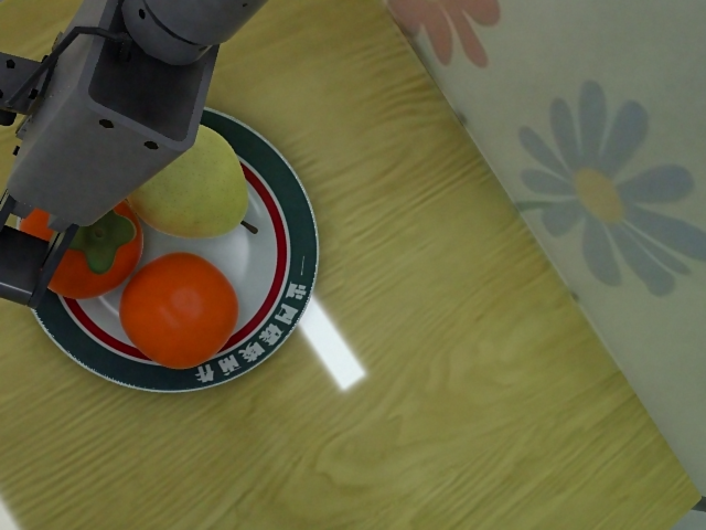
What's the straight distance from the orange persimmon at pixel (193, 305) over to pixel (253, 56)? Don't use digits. two hundred fourteen millimetres
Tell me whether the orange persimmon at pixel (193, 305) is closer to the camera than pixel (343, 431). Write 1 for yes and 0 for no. 1
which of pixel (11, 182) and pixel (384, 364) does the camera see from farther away pixel (384, 364)
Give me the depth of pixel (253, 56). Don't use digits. five hundred eighty-seven millimetres
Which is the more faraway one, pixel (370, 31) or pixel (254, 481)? pixel (370, 31)
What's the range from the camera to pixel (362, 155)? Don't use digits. five hundred ninety-eight millimetres
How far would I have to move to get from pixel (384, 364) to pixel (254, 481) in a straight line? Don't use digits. one hundred twenty-four millimetres
